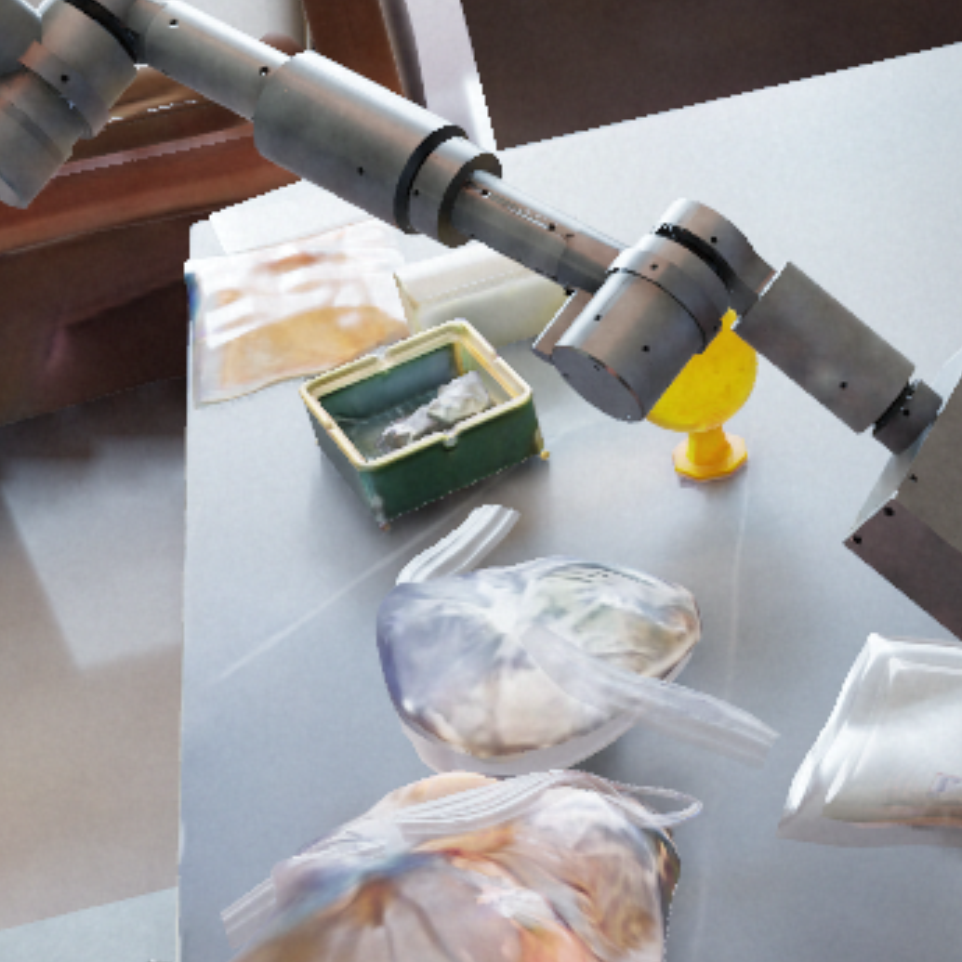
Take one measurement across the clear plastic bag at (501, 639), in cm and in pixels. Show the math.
Real size ≈ 16.9 cm
Edges: (377, 643), (699, 635)
Size in the image = √((699 - 377)² + (643 - 635)²) = 322 px
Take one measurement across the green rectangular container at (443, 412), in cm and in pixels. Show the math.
Real size ≈ 12.6 cm
Edges: (331, 462), (521, 378)
Size in the image = √((521 - 331)² + (462 - 378)²) = 208 px
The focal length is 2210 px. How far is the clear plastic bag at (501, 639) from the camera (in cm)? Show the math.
Depth = focal length · real size / size in the image = 2210 · 16.9 / 322 = 116.0 cm
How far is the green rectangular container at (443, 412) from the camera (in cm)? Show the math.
Depth = focal length · real size / size in the image = 2210 · 12.6 / 208 = 133.9 cm
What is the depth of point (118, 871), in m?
1.79
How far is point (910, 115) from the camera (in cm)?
161.9
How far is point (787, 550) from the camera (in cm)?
123.6
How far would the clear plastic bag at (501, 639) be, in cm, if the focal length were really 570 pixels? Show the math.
Depth = focal length · real size / size in the image = 570 · 16.9 / 322 = 29.9 cm
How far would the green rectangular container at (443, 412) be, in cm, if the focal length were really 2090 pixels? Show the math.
Depth = focal length · real size / size in the image = 2090 · 12.6 / 208 = 126.6 cm
